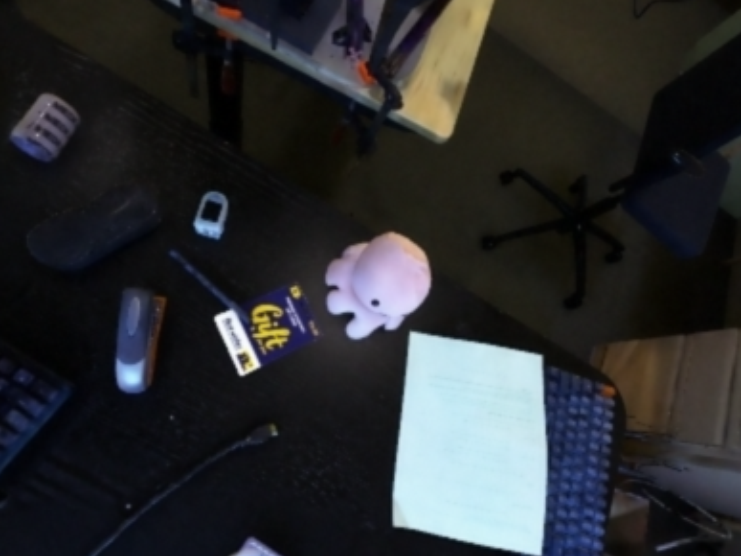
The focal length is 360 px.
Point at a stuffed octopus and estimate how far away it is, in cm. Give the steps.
Pixel: (368, 269)
Edges: (327, 303), (428, 267)
Apparent size = √((428 − 327)² + (303 − 267)²) = 107 px
True size ≈ 15.6 cm
Depth = focal length × true size / apparent size = 360 × 15.6 / 107 = 52.5 cm
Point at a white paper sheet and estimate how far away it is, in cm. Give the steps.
Pixel: (450, 463)
Edges: (465, 540), (486, 343)
Apparent size = √((486 − 465)² + (540 − 343)²) = 198 px
True size ≈ 28.4 cm
Depth = focal length × true size / apparent size = 360 × 28.4 / 198 = 51.6 cm
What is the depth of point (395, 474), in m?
0.53
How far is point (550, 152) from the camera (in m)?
1.82
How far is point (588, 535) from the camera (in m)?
0.54
